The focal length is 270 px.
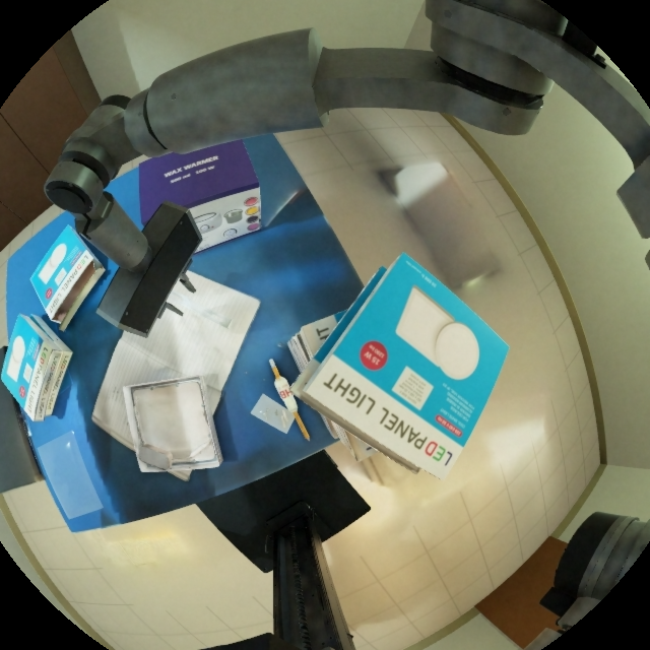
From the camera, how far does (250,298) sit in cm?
49.5

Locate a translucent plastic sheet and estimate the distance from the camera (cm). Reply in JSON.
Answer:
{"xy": [82, 493], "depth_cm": 33.2}

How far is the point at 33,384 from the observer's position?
0.312 m

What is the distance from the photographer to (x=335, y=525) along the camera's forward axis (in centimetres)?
78.2

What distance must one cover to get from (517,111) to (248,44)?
0.126 meters

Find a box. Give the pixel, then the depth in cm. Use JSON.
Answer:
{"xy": [65, 355], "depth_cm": 38.5}

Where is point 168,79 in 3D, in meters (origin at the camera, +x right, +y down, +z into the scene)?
(-0.081, -0.127, 0.080)

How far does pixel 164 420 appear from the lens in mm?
409

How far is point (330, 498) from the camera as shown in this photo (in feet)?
2.636

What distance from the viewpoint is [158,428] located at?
0.404 metres

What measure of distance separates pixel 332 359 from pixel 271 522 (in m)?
0.842

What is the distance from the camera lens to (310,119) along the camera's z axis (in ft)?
0.336

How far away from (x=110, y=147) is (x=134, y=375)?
0.435 m

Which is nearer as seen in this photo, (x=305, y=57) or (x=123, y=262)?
(x=305, y=57)

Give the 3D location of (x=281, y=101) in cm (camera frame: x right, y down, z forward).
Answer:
(-1.9, -10.0, 9.0)

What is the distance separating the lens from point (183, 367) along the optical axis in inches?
17.68

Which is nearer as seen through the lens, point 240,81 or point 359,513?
point 240,81

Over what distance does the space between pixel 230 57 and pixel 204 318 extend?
0.453 metres

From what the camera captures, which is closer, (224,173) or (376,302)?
(376,302)
